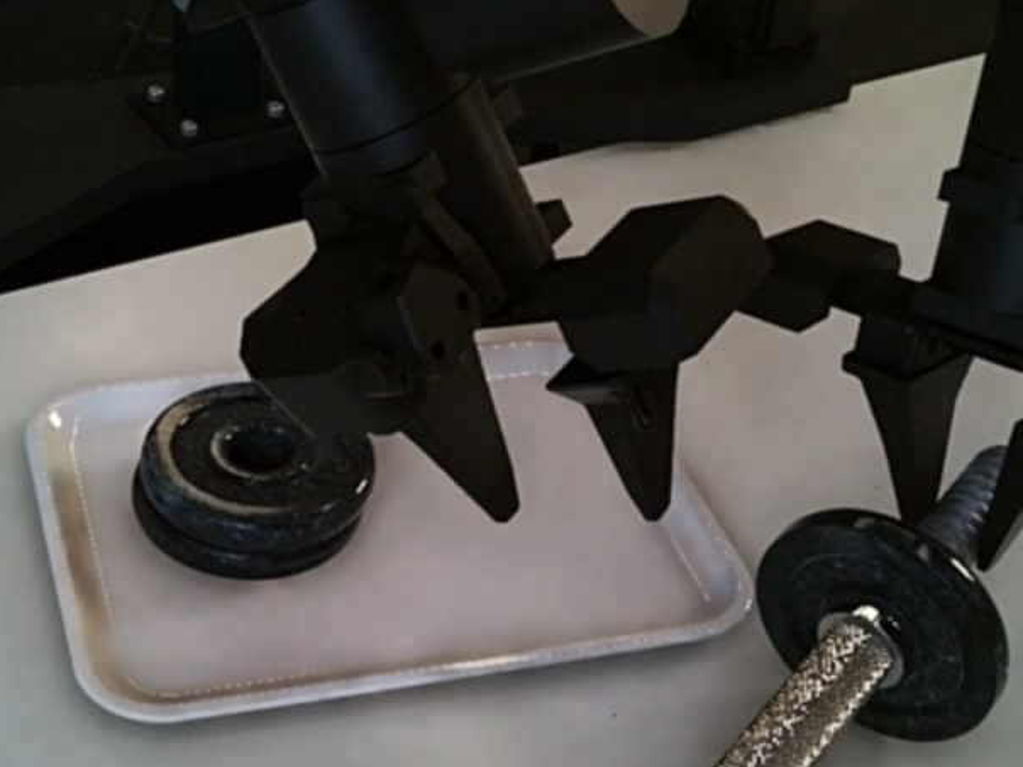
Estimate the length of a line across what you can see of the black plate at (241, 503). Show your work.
True size ≈ 9.1 cm
Edge pixels: (150, 426), (354, 518)
Apparent size = √((354 - 150)² + (518 - 426)²) = 224 px
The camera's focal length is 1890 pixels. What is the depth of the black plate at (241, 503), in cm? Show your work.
Depth = focal length · true size / apparent size = 1890 · 9.1 / 224 = 76.8 cm
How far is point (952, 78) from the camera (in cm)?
113.1
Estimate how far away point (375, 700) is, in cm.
68.9
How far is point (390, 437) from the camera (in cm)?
80.7
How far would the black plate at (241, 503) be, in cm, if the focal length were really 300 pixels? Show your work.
Depth = focal length · true size / apparent size = 300 · 9.1 / 224 = 12.2 cm
